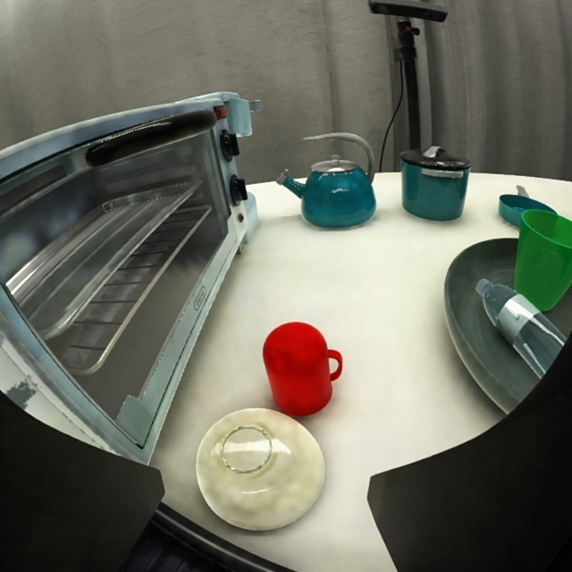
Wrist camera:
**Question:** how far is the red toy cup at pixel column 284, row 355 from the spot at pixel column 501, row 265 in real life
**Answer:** 0.274 m

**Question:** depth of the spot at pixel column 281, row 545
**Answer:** 0.117 m

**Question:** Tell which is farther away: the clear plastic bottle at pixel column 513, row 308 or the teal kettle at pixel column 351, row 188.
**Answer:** The teal kettle

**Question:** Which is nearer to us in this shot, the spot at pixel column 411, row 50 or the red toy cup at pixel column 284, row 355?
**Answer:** The red toy cup at pixel column 284, row 355

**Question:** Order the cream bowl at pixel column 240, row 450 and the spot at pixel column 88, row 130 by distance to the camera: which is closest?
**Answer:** The spot at pixel column 88, row 130

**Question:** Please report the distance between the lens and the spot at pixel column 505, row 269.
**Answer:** 0.266 m

